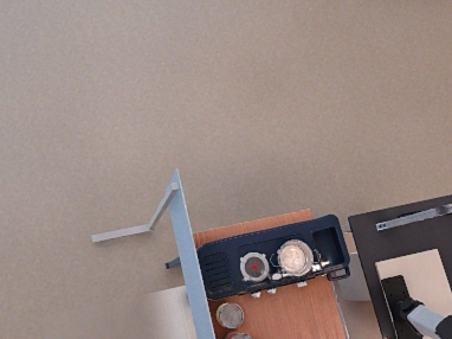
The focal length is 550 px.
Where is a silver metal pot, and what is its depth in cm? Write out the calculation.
Location: (302, 256)
Endpoints: (280, 250), (312, 266)
Span in the image = sqrt((312 - 280)**2 + (266 - 250)**2) = 36 px
Physical span ~ 9.6 cm
Distance from the camera = focal length * physical span / span in the image = 550 * 9.6 / 36 = 146.7 cm
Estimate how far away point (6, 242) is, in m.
2.253
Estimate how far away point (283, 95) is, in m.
2.550
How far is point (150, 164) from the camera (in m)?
2.400
